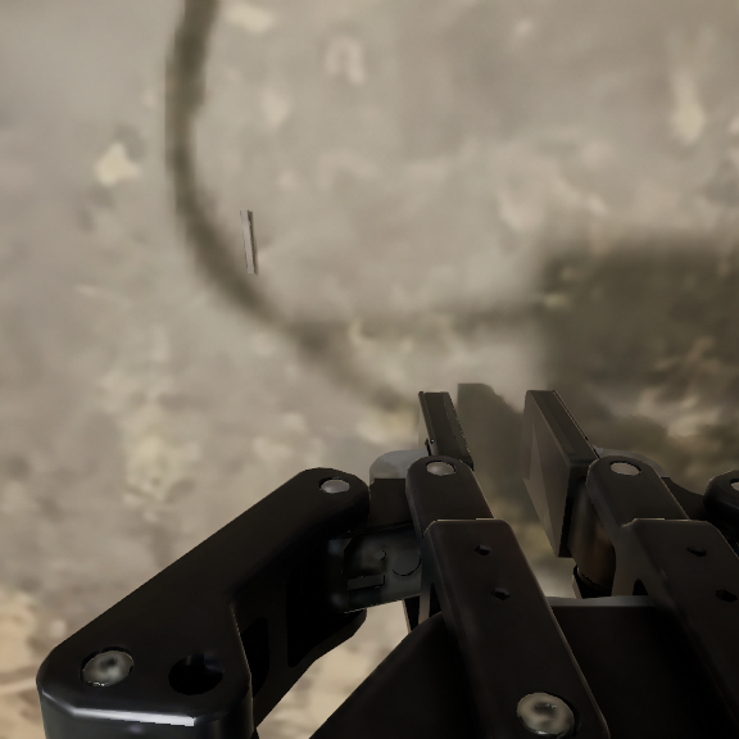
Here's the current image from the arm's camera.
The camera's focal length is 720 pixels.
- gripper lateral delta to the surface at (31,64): 10.7 cm left
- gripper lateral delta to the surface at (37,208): 11.1 cm left
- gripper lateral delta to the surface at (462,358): 0.1 cm left
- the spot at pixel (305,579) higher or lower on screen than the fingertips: lower
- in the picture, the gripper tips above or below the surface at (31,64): below
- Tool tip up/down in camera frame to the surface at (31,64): up
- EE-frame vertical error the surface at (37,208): 4.7 cm up
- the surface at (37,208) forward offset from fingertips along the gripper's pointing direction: 3.2 cm
